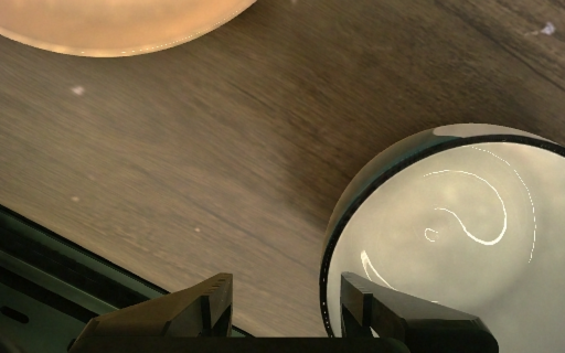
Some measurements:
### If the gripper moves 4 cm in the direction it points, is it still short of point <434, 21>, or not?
Yes.

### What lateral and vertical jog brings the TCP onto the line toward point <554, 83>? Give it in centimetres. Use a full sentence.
For a straight-on approach to point <554, 83>, shift the end effector 12.0 cm to the right and 7.2 cm up.

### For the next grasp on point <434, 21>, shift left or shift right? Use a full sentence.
For alignment with point <434, 21>, the direction of travel is right.

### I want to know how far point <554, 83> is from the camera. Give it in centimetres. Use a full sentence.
In camera coordinates, point <554, 83> has a depth of 20.3 cm.

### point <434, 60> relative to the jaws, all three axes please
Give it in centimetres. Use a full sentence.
I can touch point <434, 60> with my fingertips by moving 6.6 cm to the right, 8.2 cm up and 5.5 cm forward.

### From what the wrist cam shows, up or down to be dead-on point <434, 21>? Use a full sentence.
To line up on point <434, 21>, the camera view shows the gripper should go up.

